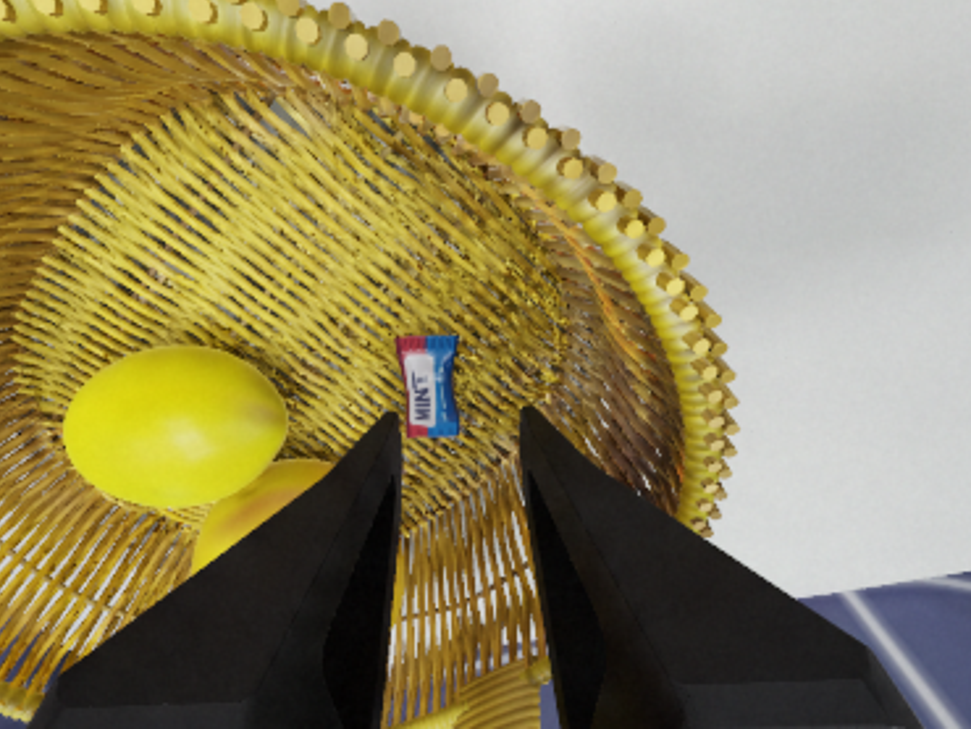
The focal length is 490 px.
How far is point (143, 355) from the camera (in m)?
0.158
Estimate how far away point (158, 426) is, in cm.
14.4
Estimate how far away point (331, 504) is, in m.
0.071
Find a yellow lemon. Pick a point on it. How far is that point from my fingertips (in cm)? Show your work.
Where the fingertips would meet: pixel (460, 429), depth ≈ 11.7 cm
Yellow lemon: pixel (179, 413), depth ≈ 14.5 cm
Forward = object depth − fingertip depth = 14.5 − 11.7 = 2.8 cm
Right of the fingertips ≈ -8.3 cm
Down from the fingertips ≈ 0.0 cm
Straight-line distance = √(forward² + right² + down²) = √(2.8² + (-8.3)² + 0.0²) = 8.8 cm
